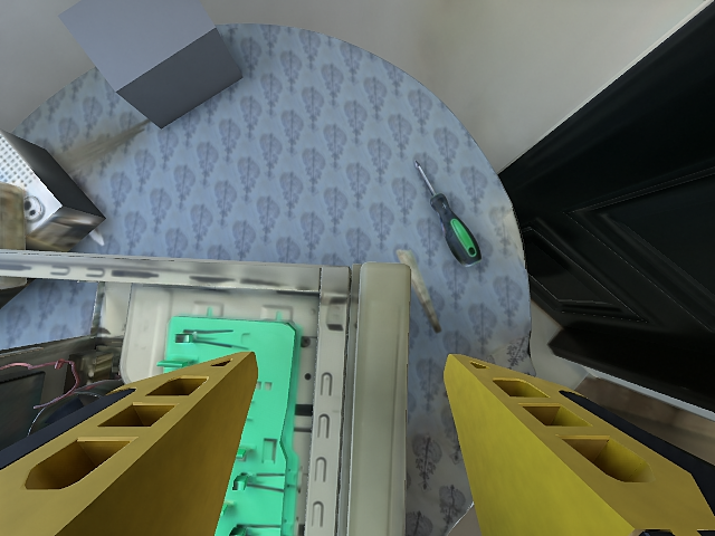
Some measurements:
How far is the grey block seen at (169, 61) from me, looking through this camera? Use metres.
0.282 metres

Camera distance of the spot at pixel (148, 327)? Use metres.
0.148 metres

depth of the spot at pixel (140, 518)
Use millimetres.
40 millimetres

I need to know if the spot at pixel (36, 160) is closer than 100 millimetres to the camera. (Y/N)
N

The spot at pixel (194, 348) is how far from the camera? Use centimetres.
14.3 centimetres

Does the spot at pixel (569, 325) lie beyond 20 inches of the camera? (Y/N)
Y

